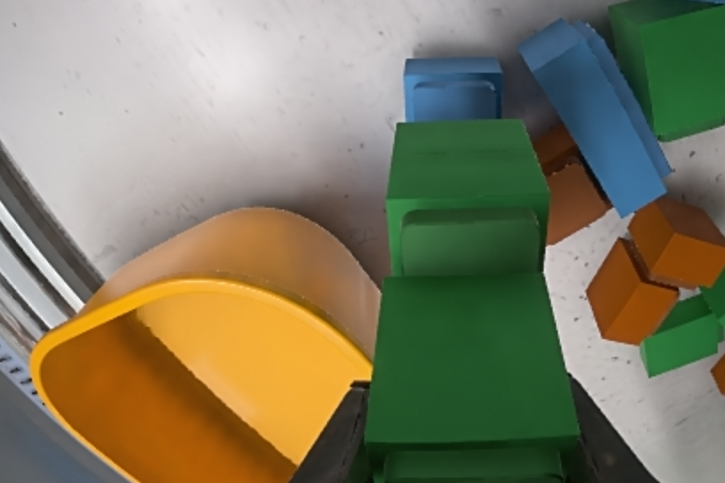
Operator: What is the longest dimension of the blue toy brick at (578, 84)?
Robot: Roughly 7.0 centimeters.
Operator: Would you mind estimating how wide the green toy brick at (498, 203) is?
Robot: Roughly 3.1 centimeters.
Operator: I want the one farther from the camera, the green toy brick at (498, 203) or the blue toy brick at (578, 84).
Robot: The blue toy brick.
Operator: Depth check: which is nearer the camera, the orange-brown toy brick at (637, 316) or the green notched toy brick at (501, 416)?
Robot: The green notched toy brick.
